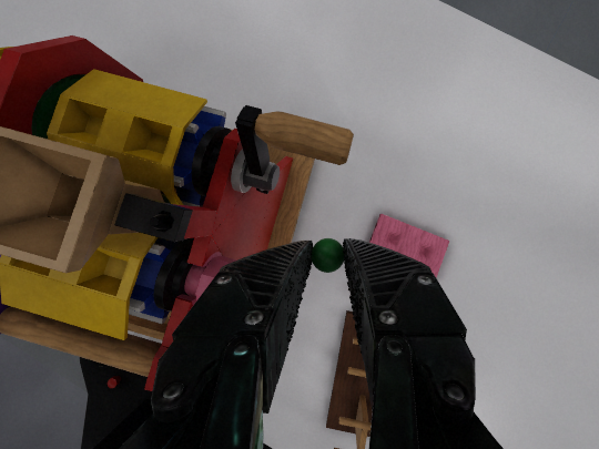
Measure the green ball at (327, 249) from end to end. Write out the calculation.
Actual size: about 1.7 cm
Edges: (327, 238), (327, 272)
Size in pixels = 272 - 238 = 34 px
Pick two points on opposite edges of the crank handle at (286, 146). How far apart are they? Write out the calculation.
Actual size: about 6.2 cm
Edges: (239, 138), (348, 157)
Size in pixels = sqrt((348 - 239)^2 + (157 - 138)^2) = 111 px
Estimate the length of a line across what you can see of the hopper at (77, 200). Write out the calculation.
Actual size: about 4.6 cm
Edges: (59, 271), (91, 150)
Size in pixels = sqrt((91 - 59)^2 + (271 - 150)^2) = 125 px
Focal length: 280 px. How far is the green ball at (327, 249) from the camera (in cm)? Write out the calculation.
Depth = focal length * actual size / size in pixels = 280 * 1.7 / 34 = 14.0 cm
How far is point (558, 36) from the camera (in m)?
1.207
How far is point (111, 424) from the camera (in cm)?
77.7
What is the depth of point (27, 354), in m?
1.094
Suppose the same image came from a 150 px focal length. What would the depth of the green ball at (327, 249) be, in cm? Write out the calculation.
Depth = focal length * actual size / size in pixels = 150 * 1.7 / 34 = 7.5 cm
